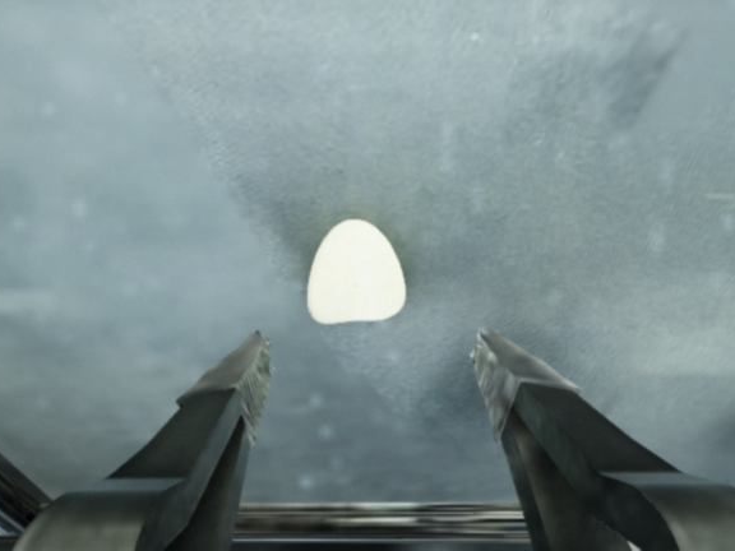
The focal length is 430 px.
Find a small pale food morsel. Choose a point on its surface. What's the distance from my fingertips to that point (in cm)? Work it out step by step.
Where the fingertips would meet: at (371, 343), depth ≈ 13.9 cm
Small pale food morsel: at (350, 285), depth ≈ 16.3 cm
Ahead = object depth − fingertip depth = 16.3 − 13.9 = 2.4 cm
Right of the fingertips ≈ -0.7 cm
Down from the fingertips ≈ -1.8 cm
Total distance = √(ahead² + right² + down²) = √(2.4² + (-0.7)² + (-1.8)²) = 3.1 cm
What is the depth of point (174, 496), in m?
0.077
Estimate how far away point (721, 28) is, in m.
0.114
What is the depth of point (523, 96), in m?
0.125
